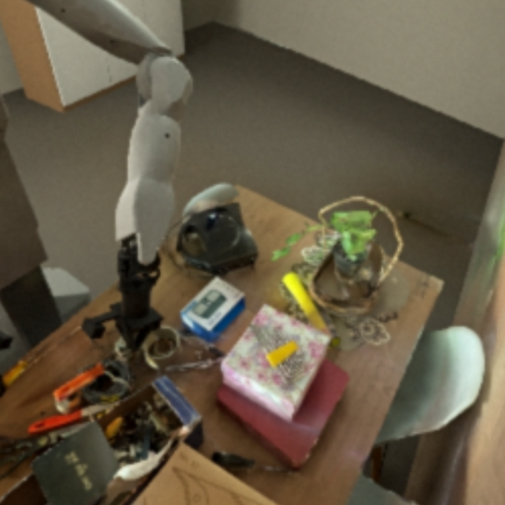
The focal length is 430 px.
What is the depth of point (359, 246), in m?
1.17
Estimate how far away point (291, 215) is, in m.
1.49
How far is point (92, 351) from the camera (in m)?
1.04
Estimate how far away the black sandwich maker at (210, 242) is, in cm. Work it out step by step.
True span ≈ 22.0 cm
Endpoints: (177, 251), (251, 233)
Span in pixels = √((251 - 177)² + (251 - 233)²) = 76 px
Depth = focal length · true span / span in pixels = 430 · 22.0 / 76 = 124.5 cm
